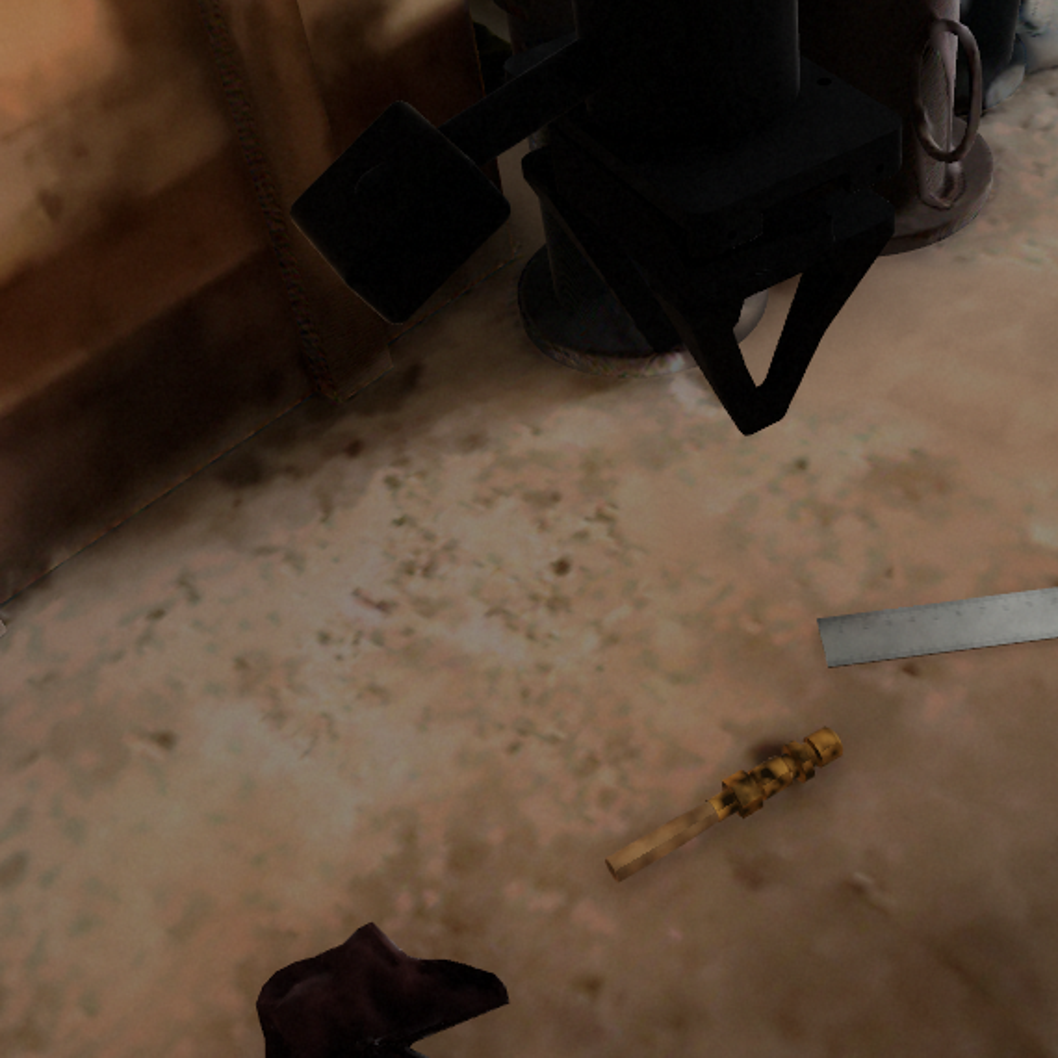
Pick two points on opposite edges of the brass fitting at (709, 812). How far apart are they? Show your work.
True span ~ 10.9 cm
Edges: (610, 872), (838, 736)
Span in pixels = sqrt((838 - 610)**2 + (872 - 736)**2) = 265 px
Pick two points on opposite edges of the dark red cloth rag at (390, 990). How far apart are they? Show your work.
True span ~ 9.0 cm
Edges: (262, 990), (506, 990)
Span in pixels = 506 - 262 = 244 px
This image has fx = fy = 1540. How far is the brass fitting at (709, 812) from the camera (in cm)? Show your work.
Distance from the camera = focal length * true span / span in pixels = 1540 * 10.9 / 265 = 63.3 cm
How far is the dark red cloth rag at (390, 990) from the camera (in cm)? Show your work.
Distance from the camera = focal length * true span / span in pixels = 1540 * 9.0 / 244 = 56.8 cm
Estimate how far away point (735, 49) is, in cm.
37.2
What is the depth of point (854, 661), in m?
0.672
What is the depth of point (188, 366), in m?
0.778
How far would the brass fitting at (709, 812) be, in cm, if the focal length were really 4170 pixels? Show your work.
Distance from the camera = focal length * true span / span in pixels = 4170 * 10.9 / 265 = 171.5 cm
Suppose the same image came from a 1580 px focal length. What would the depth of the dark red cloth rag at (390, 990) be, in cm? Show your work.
Distance from the camera = focal length * true span / span in pixels = 1580 * 9.0 / 244 = 58.3 cm
